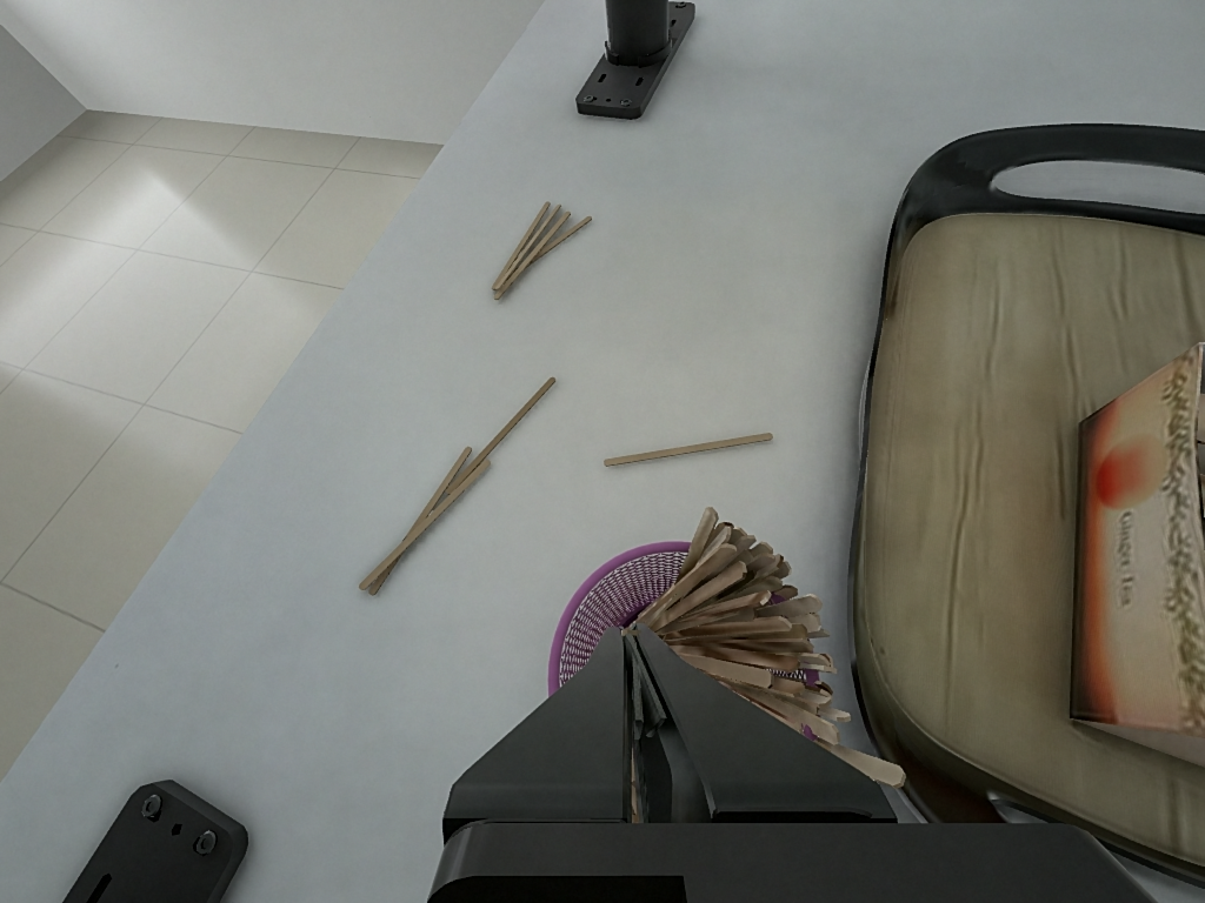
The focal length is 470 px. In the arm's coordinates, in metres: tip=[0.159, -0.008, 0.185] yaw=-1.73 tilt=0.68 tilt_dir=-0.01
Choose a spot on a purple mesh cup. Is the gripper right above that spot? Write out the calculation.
Purple mesh cup: pixel (651, 549)
Where the gripper would land: (642, 661)
Error right in the image: about 0.006 m
Error up in the image: about 0.037 m
Image right, in the arm's axes = (cos(yaw), sin(yaw)) = (cos(-1.73), sin(-1.73)) = (-0.159, -0.987)
Image up, in the arm's axes = (-sin(yaw), cos(yaw)) = (0.987, -0.159)
Move = error right * image right + error up * image up = 0.006 * (-0.159, -0.987) + 0.037 * (0.987, -0.159) = (0.036, -0.012) m
Goal = tip + move = (0.159, -0.008) + (0.036, -0.012) = (0.195, -0.020) m
Length of the move = sqrt(0.036^2 + (-0.012)^2) = 0.038 m
Lined up (within 0.02 m)? 0.038 >= 0.02, so no
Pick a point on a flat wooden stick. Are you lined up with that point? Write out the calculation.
Flat wooden stick: pixel (740, 673)
Where the gripper would land: (642, 661)
Error right in the image: about 0.036 m
Error up in the image: about -0.004 m
Image right, in the arm's axes = (cos(yaw), sin(yaw)) = (cos(-1.73), sin(-1.73)) = (-0.159, -0.987)
Image up, in the arm's axes = (-sin(yaw), cos(yaw)) = (0.987, -0.159)
Move = error right * image right + error up * image up = 0.036 * (-0.159, -0.987) + (-0.004) * (0.987, -0.159) = (-0.010, -0.035) m
Goal = tip + move = (0.159, -0.008) + (-0.010, -0.035) = (0.149, -0.043) m
Length of the move = sqrt((-0.010)^2 + (-0.035)^2) = 0.036 m
Lined up (within 0.02 m)? 0.036 >= 0.02, so no
